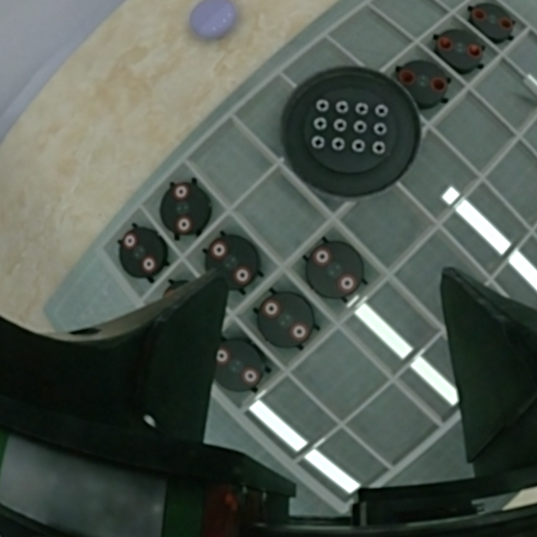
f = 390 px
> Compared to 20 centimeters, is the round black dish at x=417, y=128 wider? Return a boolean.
False
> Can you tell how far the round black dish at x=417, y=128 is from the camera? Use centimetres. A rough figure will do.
Roughly 30 centimeters.
